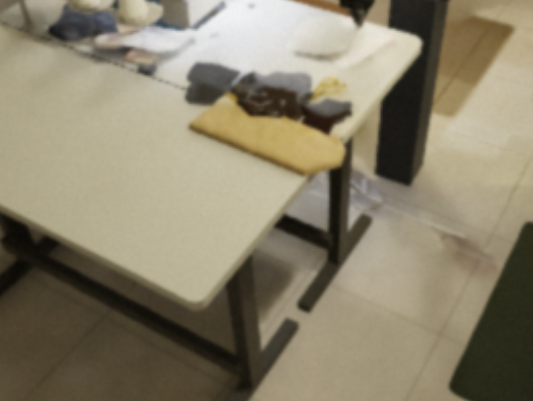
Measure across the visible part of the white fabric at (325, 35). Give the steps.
Real size: about 18.1 cm
Opposite edges: (291, 35), (357, 35)
Apparent size = 357 - 291 = 66 px
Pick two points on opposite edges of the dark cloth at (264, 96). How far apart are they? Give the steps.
Real size: about 17.8 cm
Opposite edges: (235, 96), (311, 96)
Apparent size = 311 - 235 = 76 px
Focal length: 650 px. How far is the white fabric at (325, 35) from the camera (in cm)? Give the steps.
Distance = focal length * real size / apparent size = 650 * 18.1 / 66 = 178.3 cm
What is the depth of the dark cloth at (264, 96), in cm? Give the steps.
Distance = focal length * real size / apparent size = 650 * 17.8 / 76 = 152.2 cm
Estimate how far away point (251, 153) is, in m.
1.407
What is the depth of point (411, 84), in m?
2.111
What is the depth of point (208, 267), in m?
1.194
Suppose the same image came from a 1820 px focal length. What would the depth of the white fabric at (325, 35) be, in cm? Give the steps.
Distance = focal length * real size / apparent size = 1820 * 18.1 / 66 = 499.1 cm
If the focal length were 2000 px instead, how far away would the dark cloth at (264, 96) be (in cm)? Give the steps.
Distance = focal length * real size / apparent size = 2000 * 17.8 / 76 = 468.4 cm
